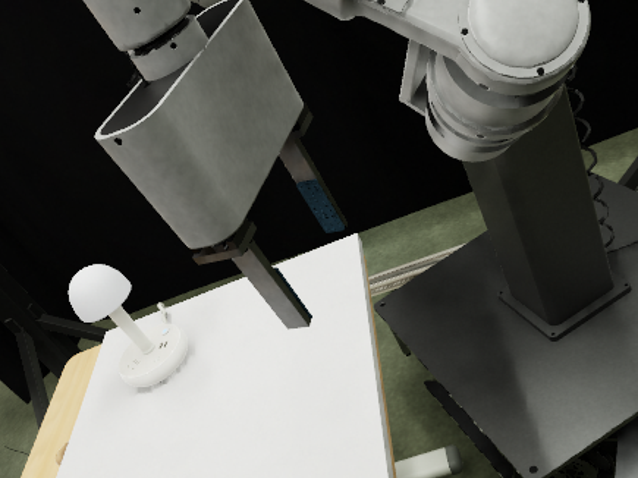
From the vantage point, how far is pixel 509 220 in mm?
1072

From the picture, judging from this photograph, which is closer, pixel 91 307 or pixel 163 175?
pixel 163 175

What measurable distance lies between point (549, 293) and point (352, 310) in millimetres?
379

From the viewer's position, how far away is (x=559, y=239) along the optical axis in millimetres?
1086

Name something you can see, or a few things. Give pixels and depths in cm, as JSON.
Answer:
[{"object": "white table lamp", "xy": [94, 291], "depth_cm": 95.3}]

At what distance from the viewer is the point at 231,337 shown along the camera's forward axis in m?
1.040

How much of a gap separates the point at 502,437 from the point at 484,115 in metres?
0.815

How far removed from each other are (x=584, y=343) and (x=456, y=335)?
0.780 ft

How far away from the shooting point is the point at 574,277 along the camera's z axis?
113.3cm

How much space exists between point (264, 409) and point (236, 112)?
55.0cm

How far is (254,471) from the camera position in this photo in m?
0.802

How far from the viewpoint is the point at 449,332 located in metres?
1.287

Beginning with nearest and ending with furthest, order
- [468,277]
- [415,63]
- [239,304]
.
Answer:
[415,63] < [239,304] < [468,277]

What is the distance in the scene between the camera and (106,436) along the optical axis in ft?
3.225

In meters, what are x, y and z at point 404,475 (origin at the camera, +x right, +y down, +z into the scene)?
(0.178, 0.496, 1.375)

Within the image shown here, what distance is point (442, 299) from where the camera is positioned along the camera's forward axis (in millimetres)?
1368

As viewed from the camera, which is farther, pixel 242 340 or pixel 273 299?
pixel 242 340

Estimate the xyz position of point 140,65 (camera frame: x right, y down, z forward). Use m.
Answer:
(-0.106, -0.103, 0.404)
